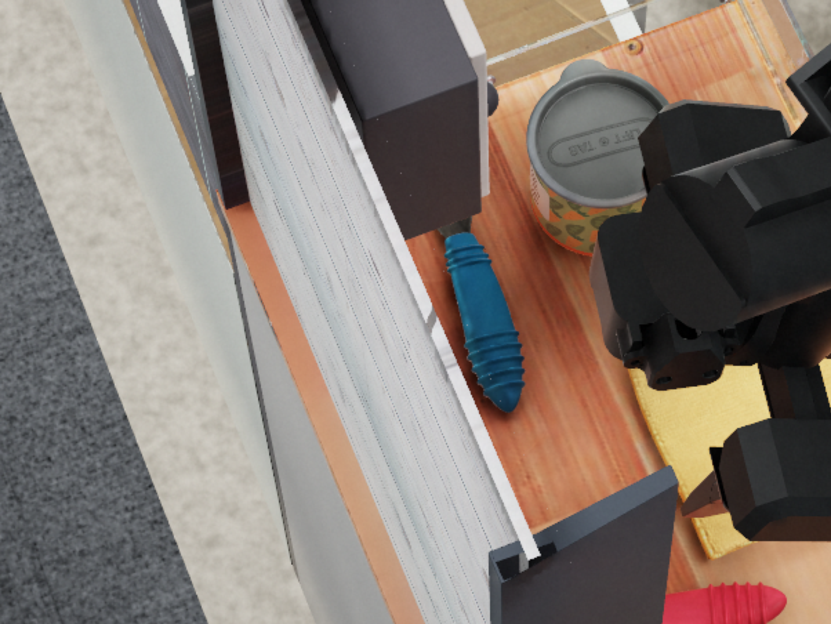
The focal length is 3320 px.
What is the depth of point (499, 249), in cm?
148.1
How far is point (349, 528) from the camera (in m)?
1.46
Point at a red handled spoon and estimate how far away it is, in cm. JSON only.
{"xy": [679, 613], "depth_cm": 140.8}
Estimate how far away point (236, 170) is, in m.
1.46
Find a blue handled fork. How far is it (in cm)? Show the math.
Pixel: (482, 337)
Endpoints: (462, 321), (509, 309)
Size in the image = √((509 - 462)² + (321 - 309)²) = 49 px
Actual size ≈ 2.2 cm
Distance = focal length · actual size / size in the image = 3320 · 2.2 / 49 = 149.1 cm
